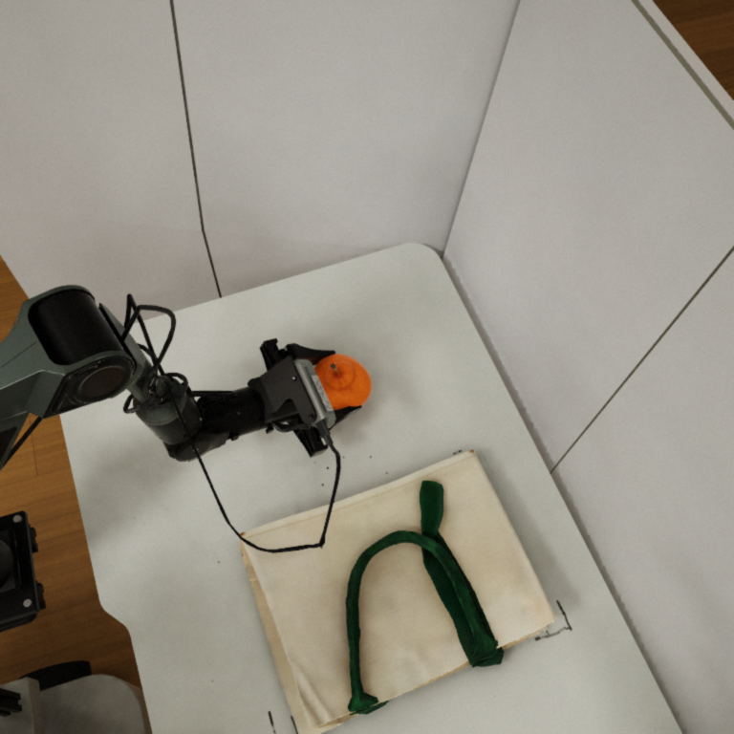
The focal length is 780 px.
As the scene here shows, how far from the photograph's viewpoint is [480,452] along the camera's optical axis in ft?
3.498

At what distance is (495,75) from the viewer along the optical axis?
0.940 metres

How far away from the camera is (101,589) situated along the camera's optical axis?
0.971 m

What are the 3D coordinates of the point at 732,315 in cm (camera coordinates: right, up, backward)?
(31.4, 4.4, -67.4)

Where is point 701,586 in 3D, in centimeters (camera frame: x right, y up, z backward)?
(34.8, -22.8, -81.7)

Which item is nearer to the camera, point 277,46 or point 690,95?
point 690,95

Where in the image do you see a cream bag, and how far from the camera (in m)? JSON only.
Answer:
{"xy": [342, 636], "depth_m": 0.922}

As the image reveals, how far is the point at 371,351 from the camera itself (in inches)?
44.73

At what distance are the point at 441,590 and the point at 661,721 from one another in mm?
293

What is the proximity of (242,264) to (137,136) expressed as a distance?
30.4cm

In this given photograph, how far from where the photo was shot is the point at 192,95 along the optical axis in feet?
3.359

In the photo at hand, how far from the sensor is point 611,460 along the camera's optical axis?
3.050ft

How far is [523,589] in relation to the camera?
36.89 inches

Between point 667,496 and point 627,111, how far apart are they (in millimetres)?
398

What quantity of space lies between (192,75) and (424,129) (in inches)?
12.00

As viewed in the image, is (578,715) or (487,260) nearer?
(578,715)

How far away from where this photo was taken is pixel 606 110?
762 mm

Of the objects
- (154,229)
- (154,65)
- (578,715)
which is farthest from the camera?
(154,229)
